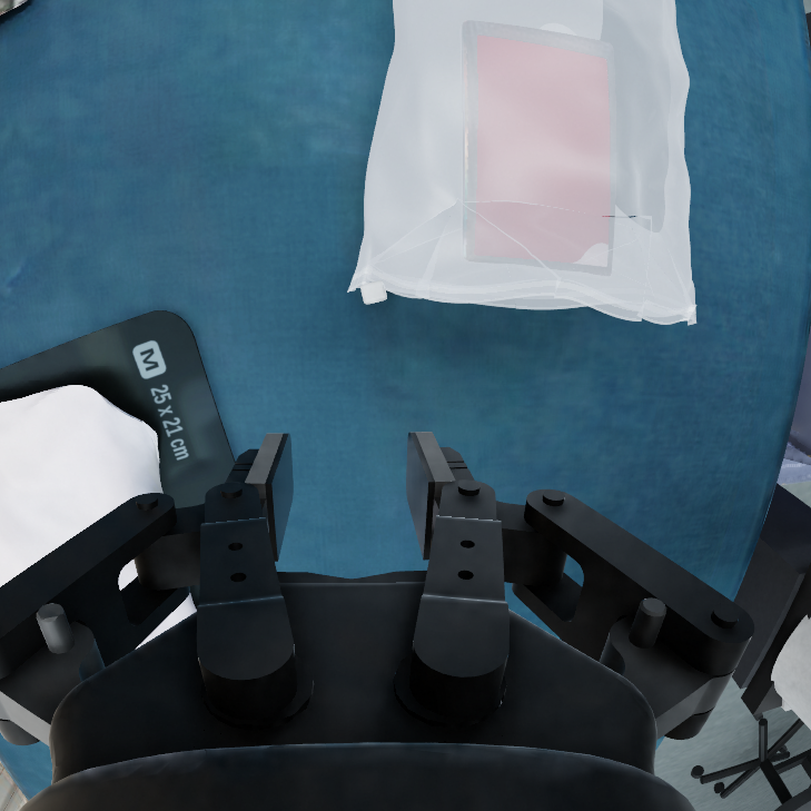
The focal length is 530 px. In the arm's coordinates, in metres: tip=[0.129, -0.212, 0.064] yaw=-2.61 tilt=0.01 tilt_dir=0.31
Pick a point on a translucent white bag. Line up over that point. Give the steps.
Translucent white bag: pixel (521, 115)
Where the gripper would land: (349, 368)
Error right in the picture ≈ 0.074 m
Error up in the picture ≈ 0.124 m
Picture right, in the arm's axes = (cos(yaw), sin(yaw)) = (cos(-2.61), sin(-2.61)) = (-0.862, -0.507)
Picture up, in the arm's axes = (-sin(yaw), cos(yaw)) = (0.507, -0.862)
Move = error right × picture right + error up × picture up = 0.074 × (-0.862, -0.507) + 0.124 × (0.507, -0.862) = (-0.001, -0.144) m
Target = tip + move = (0.129, -0.212) + (-0.001, -0.144) = (0.128, -0.356) m
Length of the move = √((-0.001)² + (-0.144)²) = 0.144 m
Lined up to begin with (within 0.02 m)? 0.144 ≥ 0.02, so no
